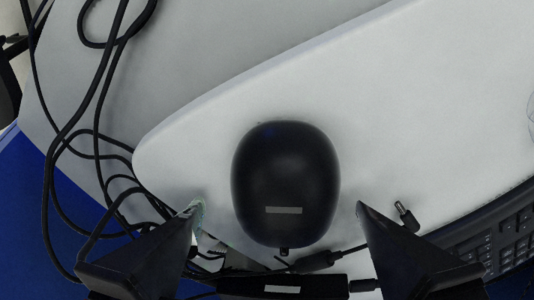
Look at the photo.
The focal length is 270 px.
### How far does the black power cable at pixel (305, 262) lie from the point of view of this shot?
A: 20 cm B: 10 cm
A

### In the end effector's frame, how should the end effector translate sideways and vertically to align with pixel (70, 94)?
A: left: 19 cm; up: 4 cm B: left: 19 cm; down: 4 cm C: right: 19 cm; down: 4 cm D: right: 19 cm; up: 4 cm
A

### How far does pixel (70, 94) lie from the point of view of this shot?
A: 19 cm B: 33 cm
A

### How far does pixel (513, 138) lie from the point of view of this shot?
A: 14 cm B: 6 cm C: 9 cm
A

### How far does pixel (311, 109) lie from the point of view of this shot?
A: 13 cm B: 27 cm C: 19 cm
A

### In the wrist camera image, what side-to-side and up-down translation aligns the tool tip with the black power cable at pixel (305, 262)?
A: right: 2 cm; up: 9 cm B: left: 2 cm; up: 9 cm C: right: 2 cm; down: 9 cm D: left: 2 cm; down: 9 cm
C

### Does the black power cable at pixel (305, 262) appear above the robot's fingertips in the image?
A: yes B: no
B

